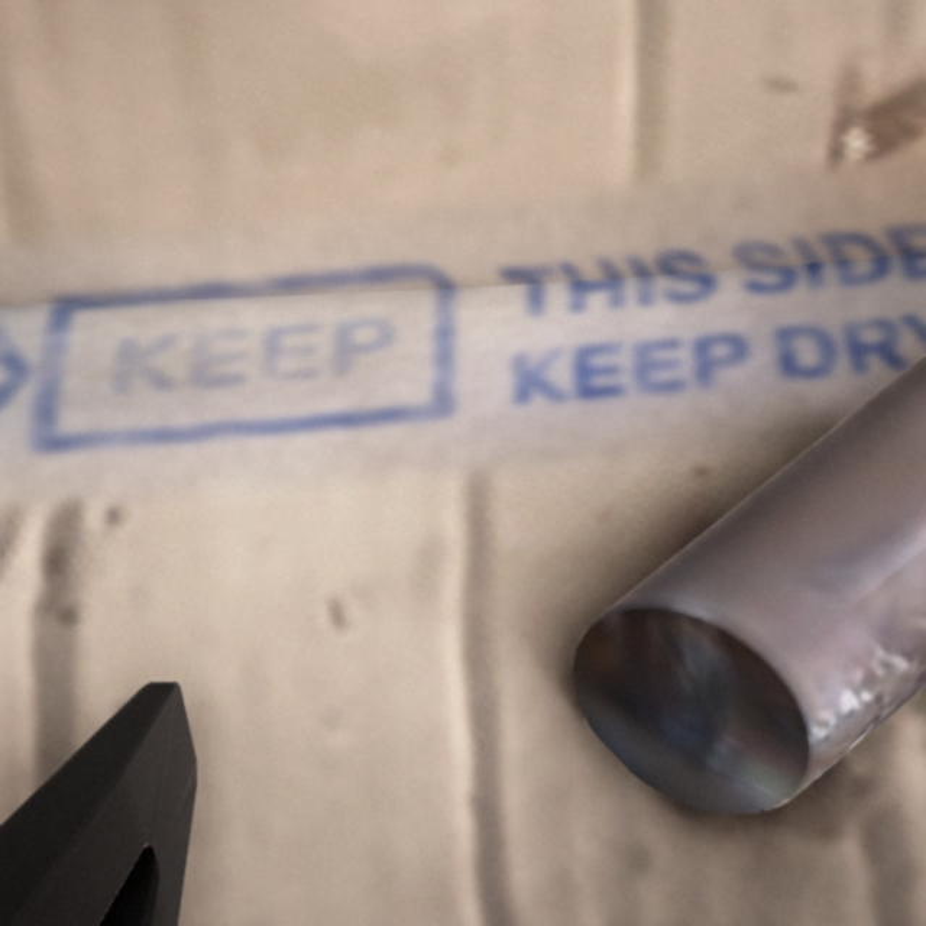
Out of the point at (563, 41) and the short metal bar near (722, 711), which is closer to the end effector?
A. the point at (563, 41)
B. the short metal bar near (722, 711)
B

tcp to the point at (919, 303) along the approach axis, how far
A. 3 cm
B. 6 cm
B

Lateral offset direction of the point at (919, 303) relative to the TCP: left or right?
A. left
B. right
B

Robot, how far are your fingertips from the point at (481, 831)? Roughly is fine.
3 cm

